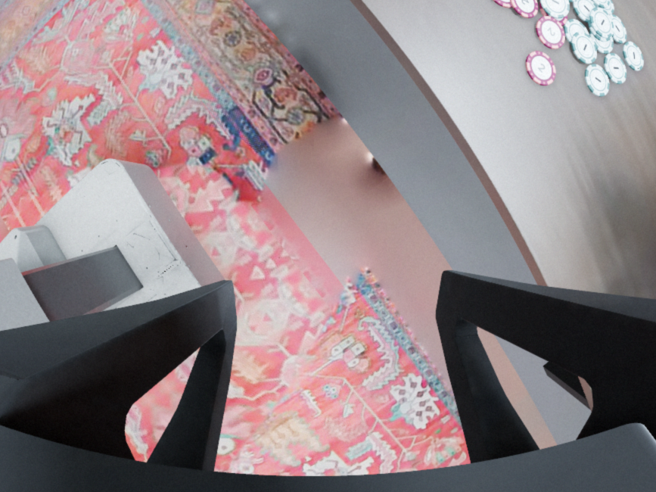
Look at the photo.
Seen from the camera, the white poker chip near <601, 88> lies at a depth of 35.2 centimetres.
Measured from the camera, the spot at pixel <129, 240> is 83.8 centimetres away.
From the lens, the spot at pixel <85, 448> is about 3.1 centimetres away.
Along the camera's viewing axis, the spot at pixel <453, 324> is 8.9 centimetres out.
